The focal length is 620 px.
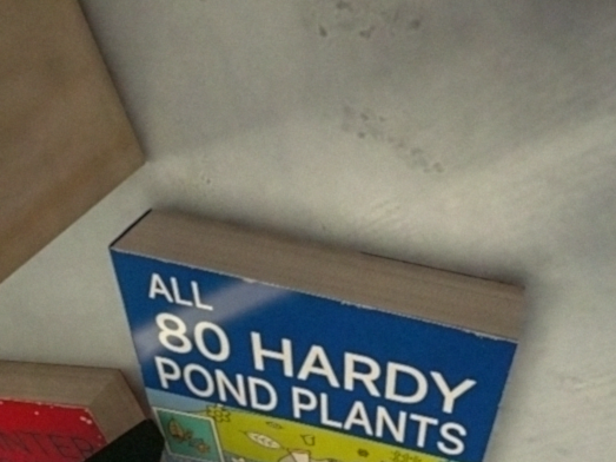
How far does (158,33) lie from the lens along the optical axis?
0.20 meters

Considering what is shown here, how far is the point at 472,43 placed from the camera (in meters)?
0.16

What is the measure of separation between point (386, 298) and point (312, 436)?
70 millimetres

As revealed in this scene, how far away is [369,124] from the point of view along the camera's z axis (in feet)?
0.61

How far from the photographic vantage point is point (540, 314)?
0.638 feet

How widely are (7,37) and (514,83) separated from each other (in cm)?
12.4

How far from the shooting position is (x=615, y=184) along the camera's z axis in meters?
0.17

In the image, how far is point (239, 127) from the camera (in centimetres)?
20.1

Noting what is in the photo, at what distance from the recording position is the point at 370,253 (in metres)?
0.21

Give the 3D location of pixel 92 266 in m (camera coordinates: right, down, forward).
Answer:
(-0.079, 0.016, 0.254)

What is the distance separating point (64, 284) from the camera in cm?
26.5

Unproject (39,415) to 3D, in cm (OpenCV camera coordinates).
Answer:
(-11.2, 8.1, 27.8)

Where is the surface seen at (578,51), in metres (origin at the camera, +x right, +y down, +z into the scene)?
(0.068, -0.044, 0.155)

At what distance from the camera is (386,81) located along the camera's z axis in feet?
0.58
